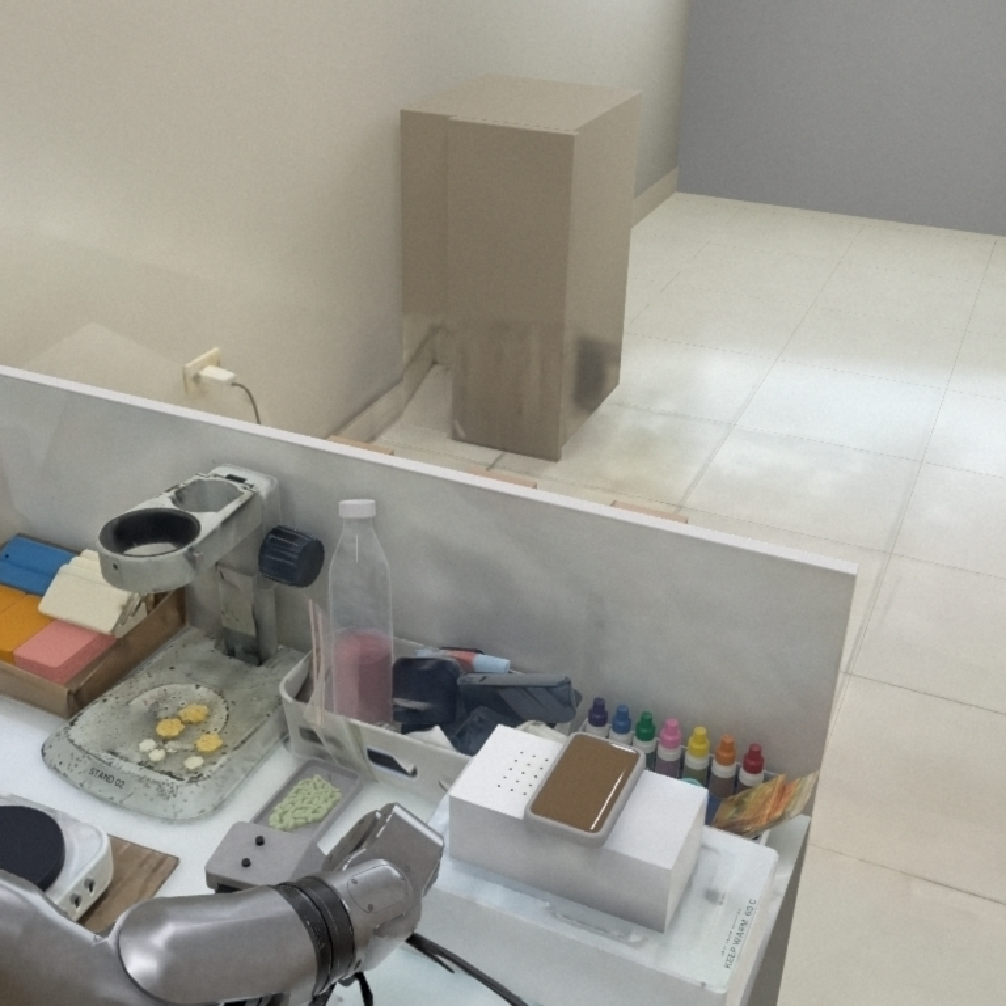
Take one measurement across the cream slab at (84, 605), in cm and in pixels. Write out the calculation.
Real size ≈ 5.6 cm
Edges: (78, 624), (96, 572)
Size in pixels = √((96 − 78)² + (624 − 572)²) = 55 px
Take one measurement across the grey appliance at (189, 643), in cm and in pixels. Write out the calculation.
Real size ≈ 31.0 cm
Edges: (145, 815), (236, 466)
Size in pixels = √((236 − 145)² + (815 − 466)²) = 361 px
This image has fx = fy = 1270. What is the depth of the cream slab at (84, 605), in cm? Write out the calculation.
Depth = focal length × real size ÷ size in pixels = 1270 × 5.6 ÷ 55 = 129.3 cm
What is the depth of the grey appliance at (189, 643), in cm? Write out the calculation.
Depth = focal length × real size ÷ size in pixels = 1270 × 31.0 ÷ 361 = 109.1 cm
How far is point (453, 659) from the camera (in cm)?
109.4
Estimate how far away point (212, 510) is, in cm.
114.8
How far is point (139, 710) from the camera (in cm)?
115.2
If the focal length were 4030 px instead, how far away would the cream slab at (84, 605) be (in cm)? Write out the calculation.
Depth = focal length × real size ÷ size in pixels = 4030 × 5.6 ÷ 55 = 410.3 cm
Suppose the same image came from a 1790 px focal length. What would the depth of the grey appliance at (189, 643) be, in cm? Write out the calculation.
Depth = focal length × real size ÷ size in pixels = 1790 × 31.0 ÷ 361 = 153.7 cm
